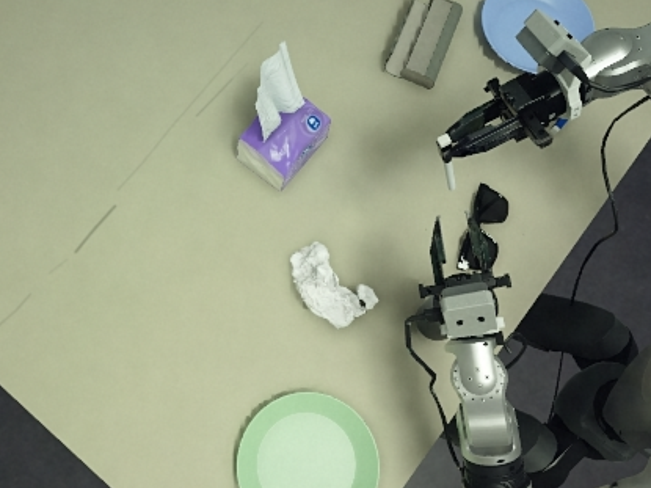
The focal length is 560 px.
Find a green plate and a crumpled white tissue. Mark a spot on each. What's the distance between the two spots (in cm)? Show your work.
Green plate: at (292, 460), depth ≈ 75.1 cm
Crumpled white tissue: at (308, 272), depth ≈ 79.5 cm
Gap in the image plane ≈ 25.5 cm
Depth gap = 79.5 - 75.1 = 4.4 cm
Distance = sqrt(gap in the image plane^2 + depth gap^2) = sqrt(25.5^2 + 4.4^2) = 25.9 cm
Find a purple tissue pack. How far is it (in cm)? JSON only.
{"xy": [281, 116], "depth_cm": 80.0}
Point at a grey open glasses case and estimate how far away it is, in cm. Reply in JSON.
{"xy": [416, 71], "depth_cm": 87.3}
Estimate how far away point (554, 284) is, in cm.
164.8
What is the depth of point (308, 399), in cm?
75.6
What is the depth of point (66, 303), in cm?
79.2
